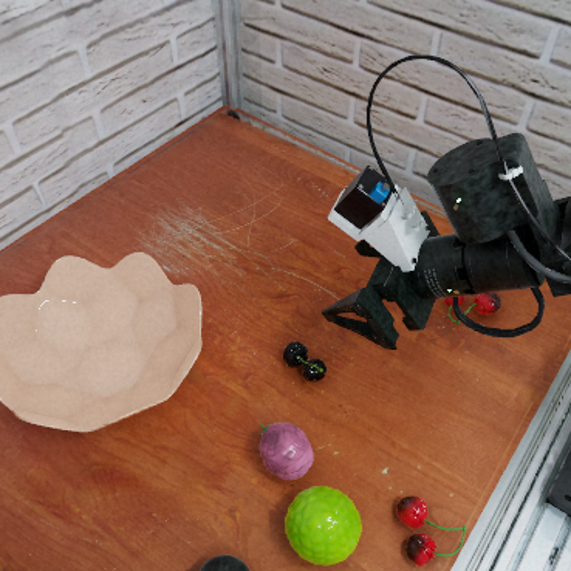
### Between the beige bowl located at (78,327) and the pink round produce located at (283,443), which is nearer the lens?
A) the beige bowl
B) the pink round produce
B)

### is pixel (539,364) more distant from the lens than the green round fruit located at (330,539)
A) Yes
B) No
A)

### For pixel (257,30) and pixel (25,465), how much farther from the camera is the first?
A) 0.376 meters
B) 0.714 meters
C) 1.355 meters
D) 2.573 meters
A)

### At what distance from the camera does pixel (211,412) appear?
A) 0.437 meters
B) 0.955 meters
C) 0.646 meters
C)

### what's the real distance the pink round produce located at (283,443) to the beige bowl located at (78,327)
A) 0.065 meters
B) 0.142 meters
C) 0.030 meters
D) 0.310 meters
D)

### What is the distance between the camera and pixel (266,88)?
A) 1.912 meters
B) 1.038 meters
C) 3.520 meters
B)

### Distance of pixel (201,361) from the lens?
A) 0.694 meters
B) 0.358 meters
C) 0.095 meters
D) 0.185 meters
A)

